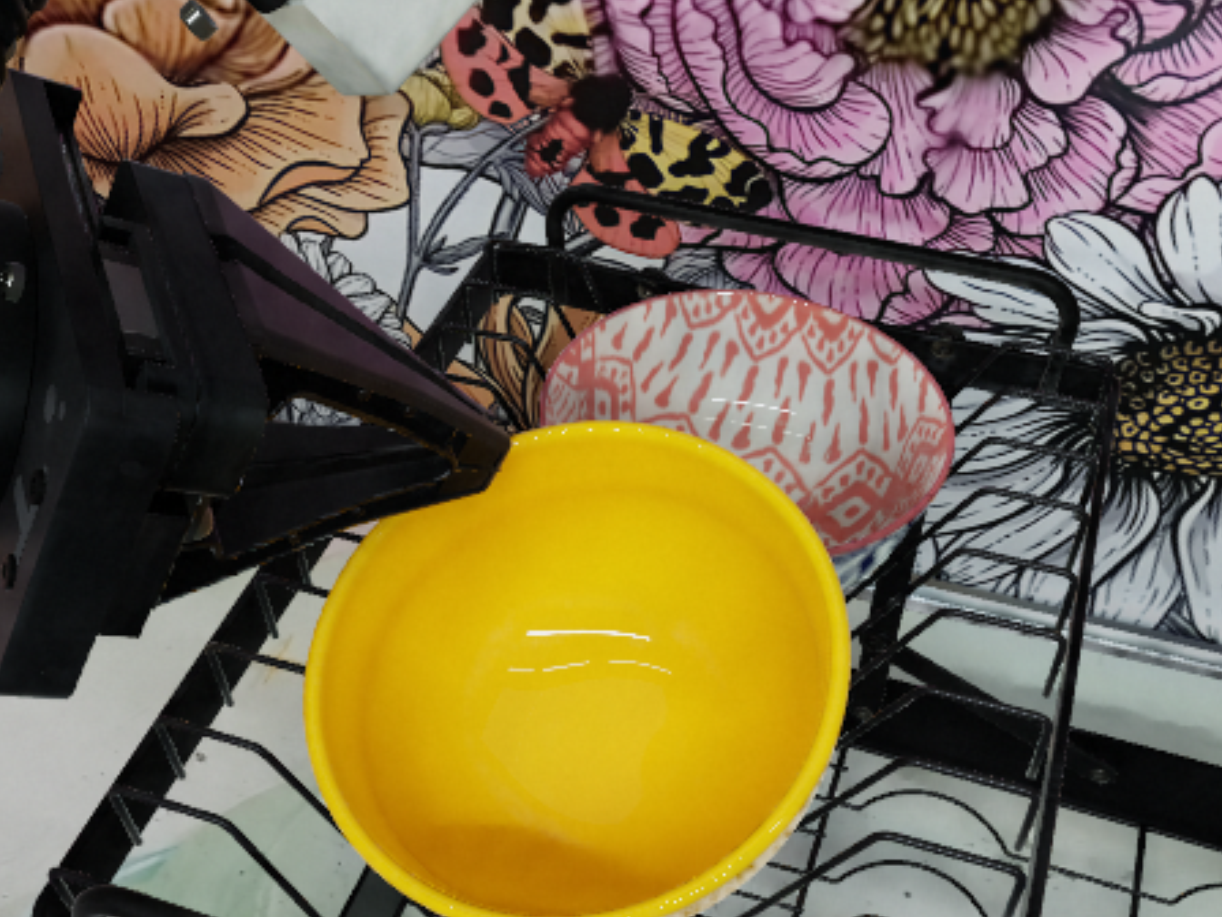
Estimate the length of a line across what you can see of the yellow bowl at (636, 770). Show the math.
True span ≈ 11.1 cm
Opposite edges: (347, 840), (820, 537)
Apparent span = √((820 - 347)² + (840 - 537)²) = 562 px
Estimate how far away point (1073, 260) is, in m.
0.550
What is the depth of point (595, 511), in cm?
31.4
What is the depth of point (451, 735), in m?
0.315
